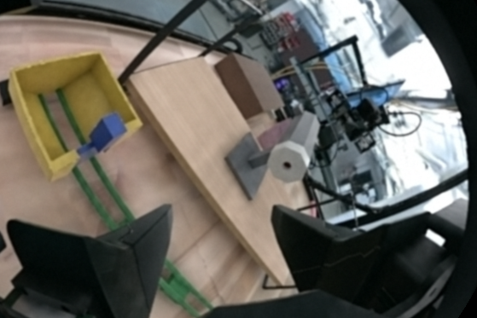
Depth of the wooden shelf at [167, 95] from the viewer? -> 248 millimetres
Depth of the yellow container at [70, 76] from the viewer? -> 147 millimetres
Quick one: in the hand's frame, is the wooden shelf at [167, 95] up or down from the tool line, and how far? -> up 74 millimetres
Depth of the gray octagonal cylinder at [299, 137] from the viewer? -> 252 millimetres
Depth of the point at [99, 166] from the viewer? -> 162 millimetres
